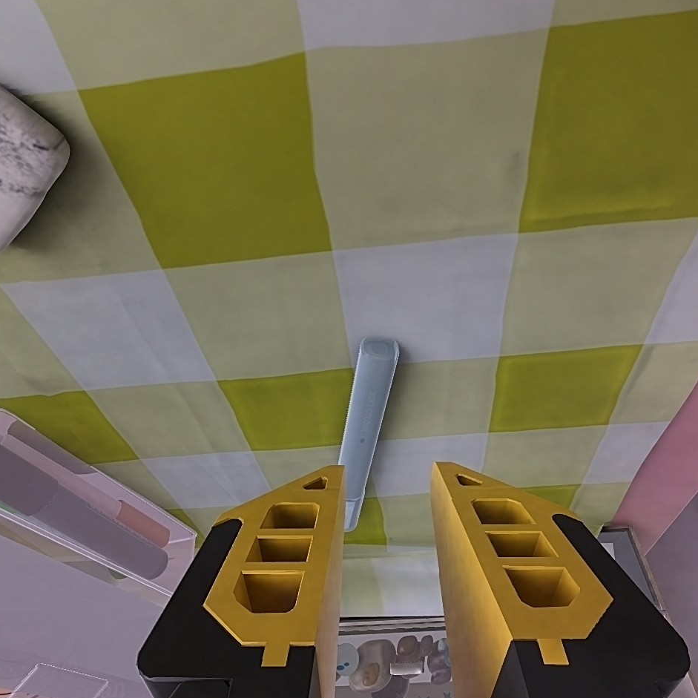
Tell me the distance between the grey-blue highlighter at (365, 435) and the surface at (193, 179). Roughly 121 millimetres.
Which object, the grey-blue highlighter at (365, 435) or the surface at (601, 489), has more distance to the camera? The surface at (601, 489), by depth.
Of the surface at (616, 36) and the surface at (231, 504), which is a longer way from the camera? The surface at (231, 504), by depth.
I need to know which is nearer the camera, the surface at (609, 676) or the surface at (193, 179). The surface at (609, 676) is the nearer one.
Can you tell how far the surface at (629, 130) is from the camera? Around 129 millimetres.
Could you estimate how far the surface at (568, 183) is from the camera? I'd estimate 140 millimetres.
